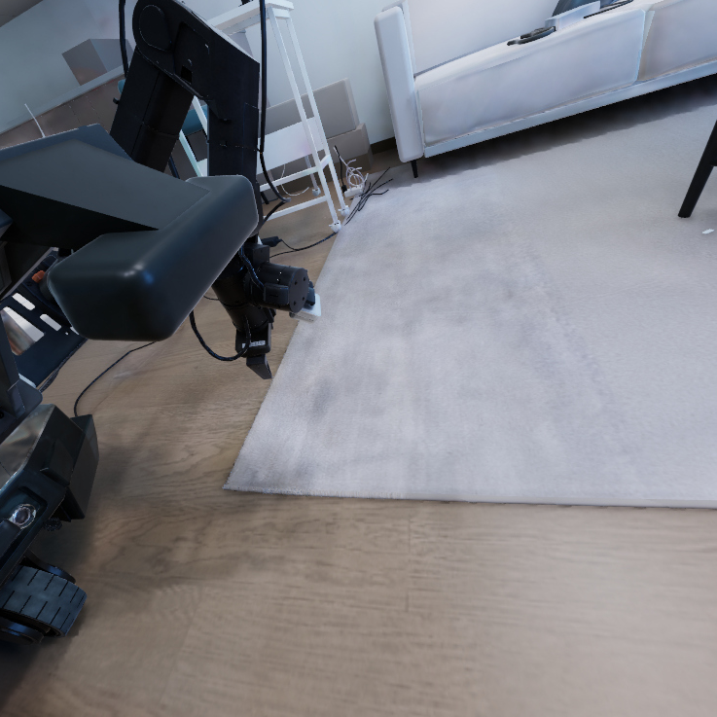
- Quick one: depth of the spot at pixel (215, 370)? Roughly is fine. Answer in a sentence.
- In camera coordinates, the spot at pixel (215, 370) has a depth of 98cm.
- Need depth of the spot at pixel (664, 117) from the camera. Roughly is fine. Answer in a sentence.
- Looking through the camera, the spot at pixel (664, 117) is about 148cm away.
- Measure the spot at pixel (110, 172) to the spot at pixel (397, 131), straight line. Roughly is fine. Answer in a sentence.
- The segment joining the spot at pixel (110, 172) and the spot at pixel (397, 131) has a length of 173cm.
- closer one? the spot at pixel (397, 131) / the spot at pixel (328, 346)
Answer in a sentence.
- Of the spot at pixel (397, 131) and the spot at pixel (328, 346), the shallower in depth is the spot at pixel (328, 346).
